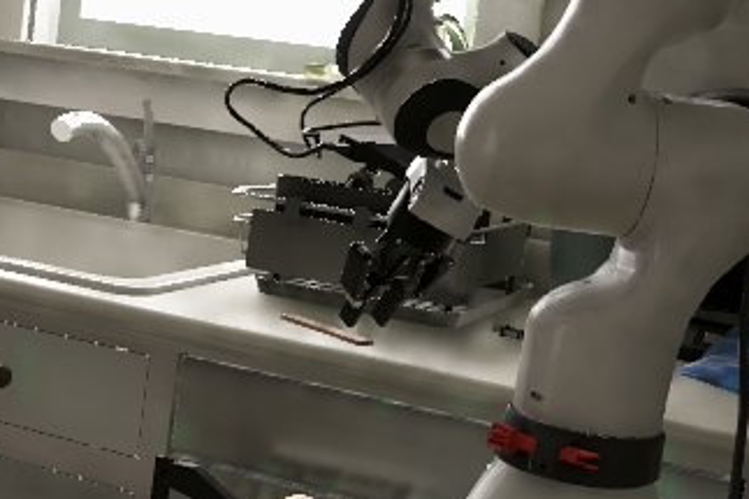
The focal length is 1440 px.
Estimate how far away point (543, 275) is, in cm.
206.7
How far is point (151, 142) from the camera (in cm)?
227.5
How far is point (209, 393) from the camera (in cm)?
160.7
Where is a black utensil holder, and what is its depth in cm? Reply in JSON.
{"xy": [304, 193], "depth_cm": 177.0}
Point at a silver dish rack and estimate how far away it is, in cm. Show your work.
Pixel: (270, 244)
Endpoints: (299, 278), (309, 218)
Size in the image = √((309 − 299)² + (278 − 218)²) = 61 px
Physical size ≈ 7.5 cm
Distance from the camera = focal length × physical size / size in the image = 1440 × 7.5 / 61 = 177.0 cm
